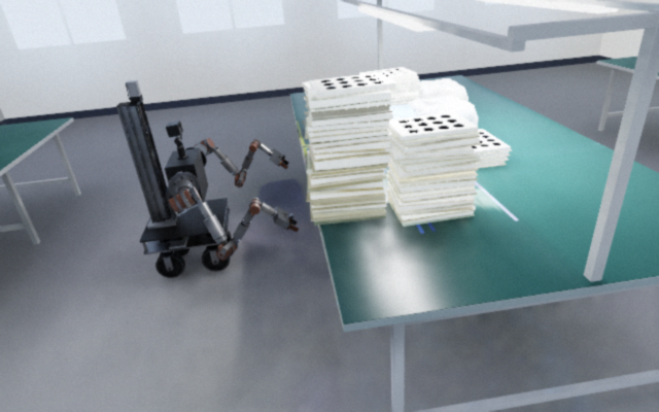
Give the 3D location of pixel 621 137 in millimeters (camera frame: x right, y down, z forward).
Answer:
(858, -201, 1282)

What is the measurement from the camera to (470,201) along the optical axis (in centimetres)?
189.6

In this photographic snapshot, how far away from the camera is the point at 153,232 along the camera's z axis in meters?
2.82

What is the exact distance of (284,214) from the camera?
8.367ft

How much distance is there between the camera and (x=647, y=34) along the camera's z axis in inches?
45.22

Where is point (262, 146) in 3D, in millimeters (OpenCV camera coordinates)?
(-501, -440, 3242)

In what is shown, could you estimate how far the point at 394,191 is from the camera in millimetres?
1913

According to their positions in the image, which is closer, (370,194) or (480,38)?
(480,38)

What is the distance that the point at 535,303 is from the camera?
1.52 meters

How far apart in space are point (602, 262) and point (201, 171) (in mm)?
2268

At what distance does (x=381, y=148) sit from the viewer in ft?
6.11

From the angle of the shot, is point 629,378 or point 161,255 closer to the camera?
point 629,378

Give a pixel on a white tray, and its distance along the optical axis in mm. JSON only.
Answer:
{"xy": [446, 130], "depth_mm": 1777}

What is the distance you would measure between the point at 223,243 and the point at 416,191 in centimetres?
119.5

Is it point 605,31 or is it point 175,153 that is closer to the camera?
point 605,31

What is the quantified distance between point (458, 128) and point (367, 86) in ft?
1.36

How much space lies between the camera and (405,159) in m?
1.78

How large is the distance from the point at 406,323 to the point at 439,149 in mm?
722
